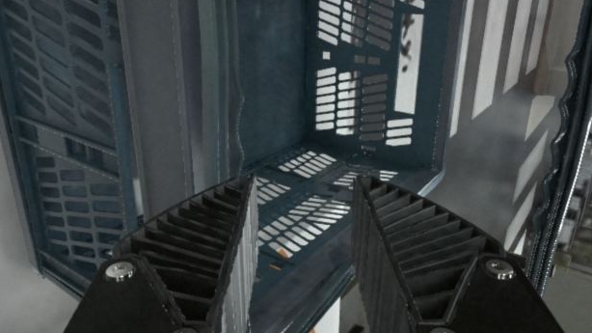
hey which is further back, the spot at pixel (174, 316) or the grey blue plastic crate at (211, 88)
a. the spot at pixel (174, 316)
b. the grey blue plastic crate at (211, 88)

b

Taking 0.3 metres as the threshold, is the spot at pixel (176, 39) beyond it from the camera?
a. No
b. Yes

a

